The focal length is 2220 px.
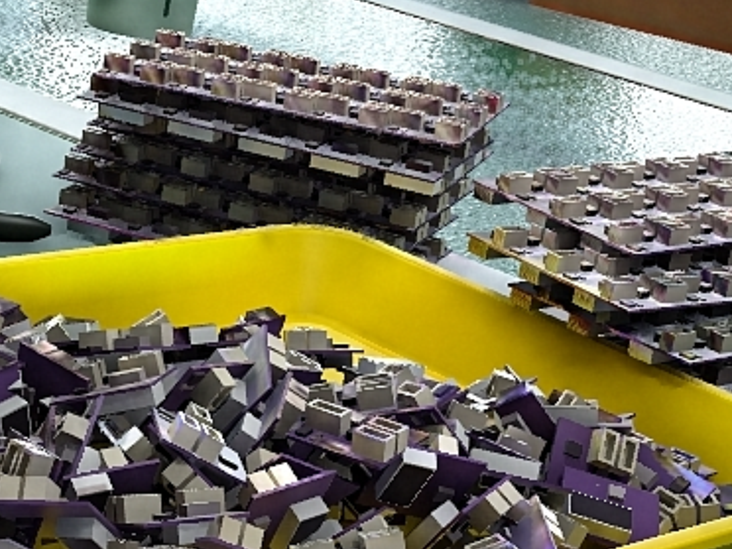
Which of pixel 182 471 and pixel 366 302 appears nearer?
pixel 182 471

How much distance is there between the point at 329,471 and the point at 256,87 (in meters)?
0.281

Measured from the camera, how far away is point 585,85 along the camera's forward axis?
1.295m

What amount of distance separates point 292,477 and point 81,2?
79.1 centimetres

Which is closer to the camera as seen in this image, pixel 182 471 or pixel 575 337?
pixel 182 471

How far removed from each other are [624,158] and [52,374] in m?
0.593

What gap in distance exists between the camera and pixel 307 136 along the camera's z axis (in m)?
0.816

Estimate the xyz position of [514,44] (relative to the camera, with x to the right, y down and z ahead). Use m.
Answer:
(0.091, -0.142, 1.378)

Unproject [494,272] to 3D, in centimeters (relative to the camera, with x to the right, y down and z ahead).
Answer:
(5.1, -0.1, 89.4)

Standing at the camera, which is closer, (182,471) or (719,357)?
(182,471)

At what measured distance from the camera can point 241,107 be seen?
82.7 centimetres

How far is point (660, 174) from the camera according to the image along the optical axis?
2.685 ft

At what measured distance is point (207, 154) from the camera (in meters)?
0.856

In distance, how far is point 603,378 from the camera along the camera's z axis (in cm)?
72.7

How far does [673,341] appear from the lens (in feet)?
2.326

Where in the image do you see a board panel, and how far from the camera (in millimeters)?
(333, 105), 812 millimeters

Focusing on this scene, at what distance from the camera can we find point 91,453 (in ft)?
1.794

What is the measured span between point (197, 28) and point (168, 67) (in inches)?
18.39
